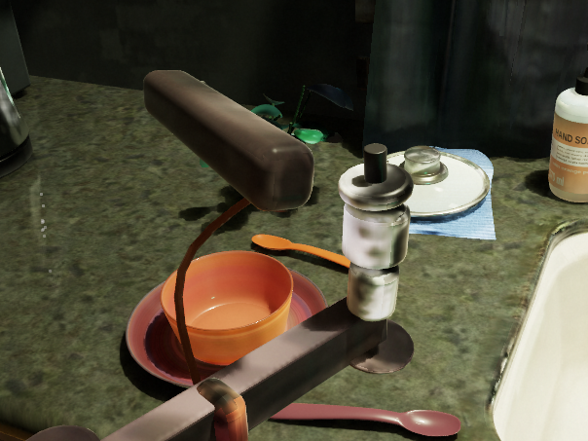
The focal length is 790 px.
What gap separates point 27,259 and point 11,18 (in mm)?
525

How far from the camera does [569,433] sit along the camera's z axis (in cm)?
88.6

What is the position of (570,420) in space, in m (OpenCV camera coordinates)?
(0.319, 0.230, 0.901)

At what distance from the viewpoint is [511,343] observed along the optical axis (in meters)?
0.718

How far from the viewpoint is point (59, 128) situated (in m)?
1.195

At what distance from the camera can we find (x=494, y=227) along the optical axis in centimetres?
88.0

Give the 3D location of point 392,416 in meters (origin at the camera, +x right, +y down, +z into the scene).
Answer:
(0.079, 0.157, 0.633)

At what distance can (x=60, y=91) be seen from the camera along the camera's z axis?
132.4 centimetres

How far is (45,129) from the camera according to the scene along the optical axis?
47.06 inches

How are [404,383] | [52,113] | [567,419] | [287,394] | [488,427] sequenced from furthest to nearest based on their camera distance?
1. [52,113]
2. [567,419]
3. [404,383]
4. [488,427]
5. [287,394]

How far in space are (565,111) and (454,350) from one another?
1.057 feet

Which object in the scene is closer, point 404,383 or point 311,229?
point 404,383

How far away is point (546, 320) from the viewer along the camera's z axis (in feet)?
2.752

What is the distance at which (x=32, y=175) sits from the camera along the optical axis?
1.069m

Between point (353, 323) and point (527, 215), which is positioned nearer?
point (353, 323)

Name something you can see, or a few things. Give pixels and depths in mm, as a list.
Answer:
- potted plant (314, 132): 883 mm
- dark pink spoon (446, 422): 632 mm
- orange spoon (276, 240): 881 mm

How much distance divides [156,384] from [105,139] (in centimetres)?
53.9

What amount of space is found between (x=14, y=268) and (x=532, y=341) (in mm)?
558
